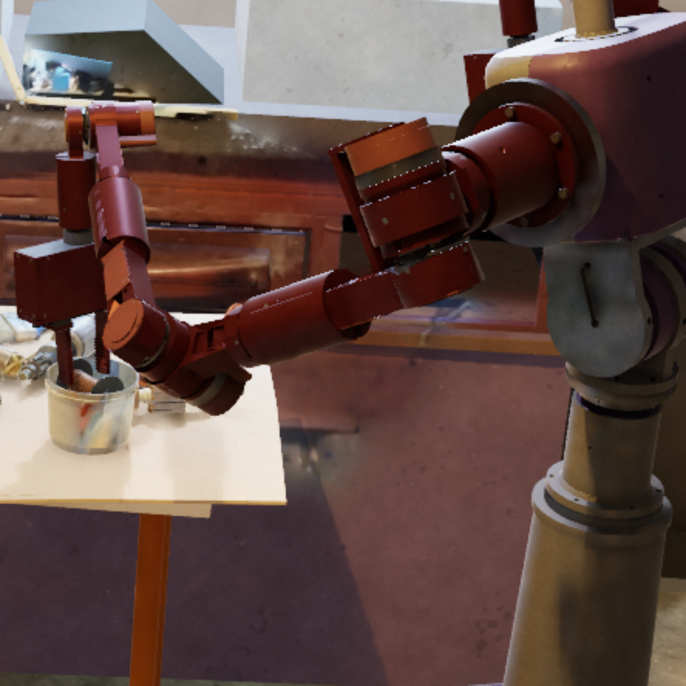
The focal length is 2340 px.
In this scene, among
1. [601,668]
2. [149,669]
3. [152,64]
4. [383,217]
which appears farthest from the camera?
[152,64]

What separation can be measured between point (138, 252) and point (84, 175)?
0.210 meters

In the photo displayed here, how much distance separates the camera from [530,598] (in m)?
2.701

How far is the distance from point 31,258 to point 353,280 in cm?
51.7

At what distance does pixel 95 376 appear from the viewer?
286.9 cm

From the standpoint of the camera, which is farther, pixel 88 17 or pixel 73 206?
pixel 88 17

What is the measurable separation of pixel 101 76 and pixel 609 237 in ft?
3.273

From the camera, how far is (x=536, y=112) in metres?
2.381

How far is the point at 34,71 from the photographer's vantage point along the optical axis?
321.1 centimetres

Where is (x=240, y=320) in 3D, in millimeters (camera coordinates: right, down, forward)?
(-105, -23, 2400)

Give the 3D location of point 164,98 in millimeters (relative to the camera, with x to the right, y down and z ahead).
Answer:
(-247, -339, 3237)

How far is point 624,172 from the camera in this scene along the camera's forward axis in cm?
243.8

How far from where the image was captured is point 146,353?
8.060 feet

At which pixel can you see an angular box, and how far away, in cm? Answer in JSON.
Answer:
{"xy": [85, 34], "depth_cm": 319.6}

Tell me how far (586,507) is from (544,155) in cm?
45.9

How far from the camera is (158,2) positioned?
3.716 m

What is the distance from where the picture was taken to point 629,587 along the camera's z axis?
265.4 cm

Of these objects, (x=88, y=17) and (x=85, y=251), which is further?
(x=88, y=17)
